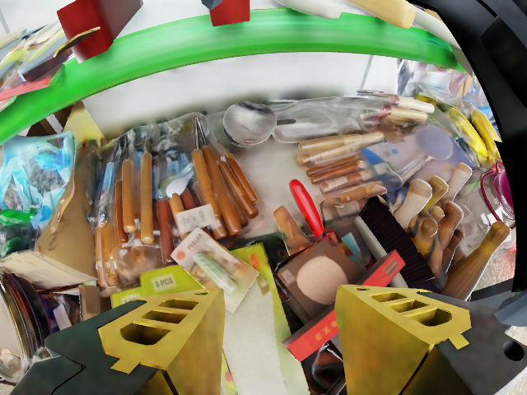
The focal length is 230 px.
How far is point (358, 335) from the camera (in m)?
0.060
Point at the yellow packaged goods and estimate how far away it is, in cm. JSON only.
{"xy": [470, 139], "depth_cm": 43.7}
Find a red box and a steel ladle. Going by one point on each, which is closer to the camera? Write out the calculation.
Red box: at (314, 336), depth ≈ 24.1 cm
Steel ladle: at (259, 118), depth ≈ 41.7 cm
Comparison: 24.1 < 41.7
Closer to the camera: red box
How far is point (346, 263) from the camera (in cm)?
33.9
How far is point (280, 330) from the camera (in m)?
0.290
